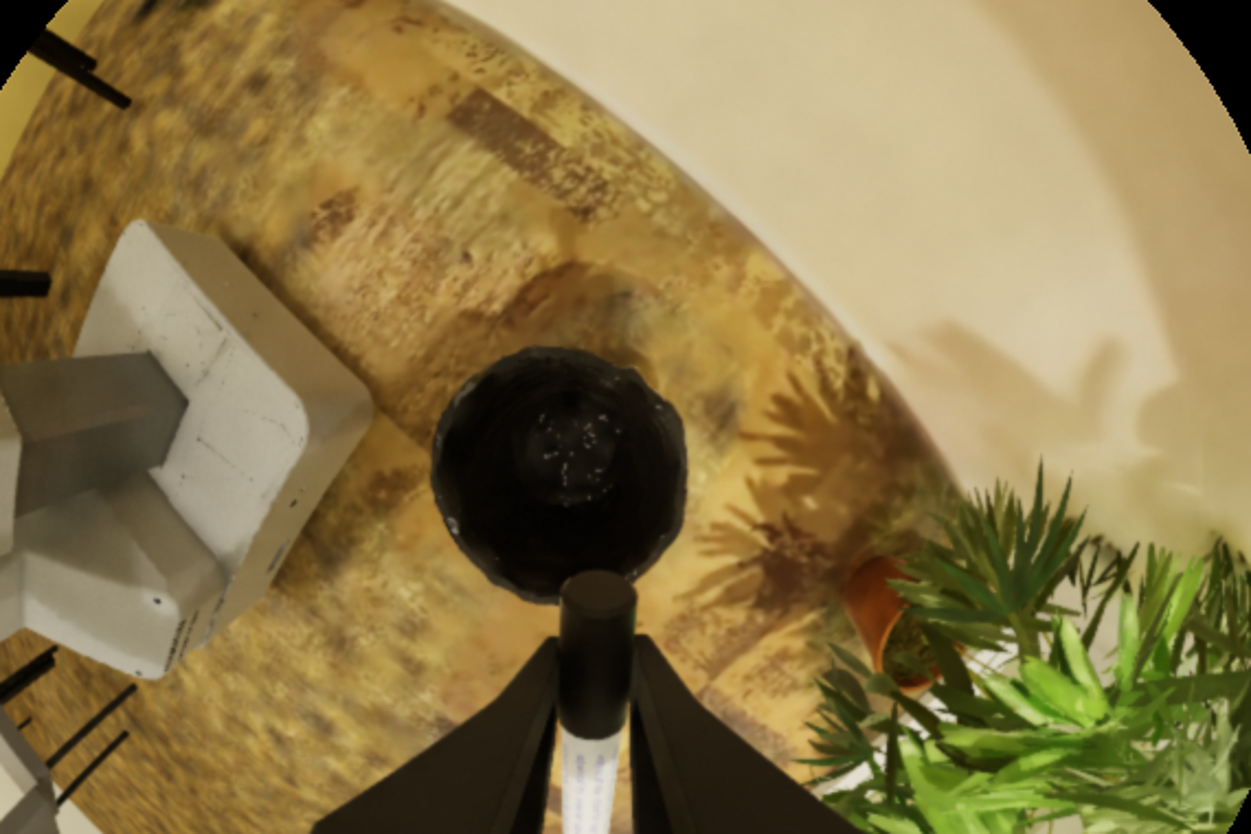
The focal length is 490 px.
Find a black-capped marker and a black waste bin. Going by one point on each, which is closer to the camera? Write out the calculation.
Black-capped marker: at (587, 804), depth ≈ 12.0 cm
Black waste bin: at (556, 475), depth ≈ 73.0 cm
Comparison: 12.0 < 73.0
Answer: black-capped marker
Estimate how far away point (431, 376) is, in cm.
71.6
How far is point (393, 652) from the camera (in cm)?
82.2
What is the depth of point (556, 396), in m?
0.693
